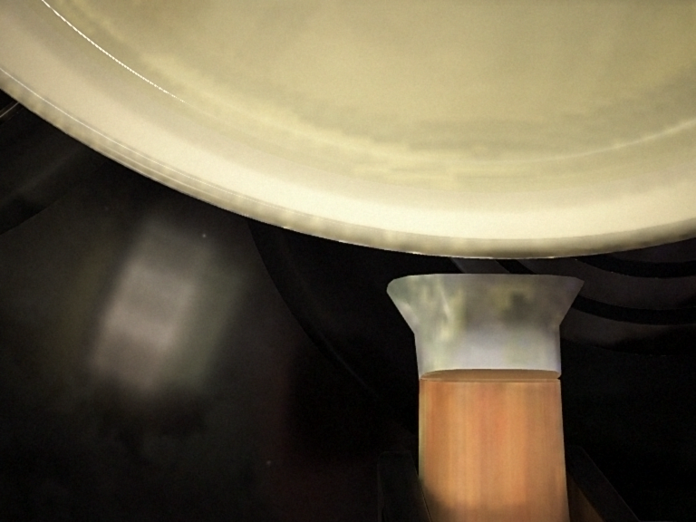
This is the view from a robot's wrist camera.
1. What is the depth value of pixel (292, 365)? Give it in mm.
205 millimeters
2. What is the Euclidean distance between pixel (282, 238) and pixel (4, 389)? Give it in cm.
7.8 centimeters
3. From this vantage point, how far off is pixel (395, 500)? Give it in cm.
14.0 centimeters
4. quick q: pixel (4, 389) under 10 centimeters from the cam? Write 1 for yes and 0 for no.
0
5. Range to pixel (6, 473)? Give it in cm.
20.4 centimeters
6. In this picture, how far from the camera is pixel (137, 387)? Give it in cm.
20.4 centimeters
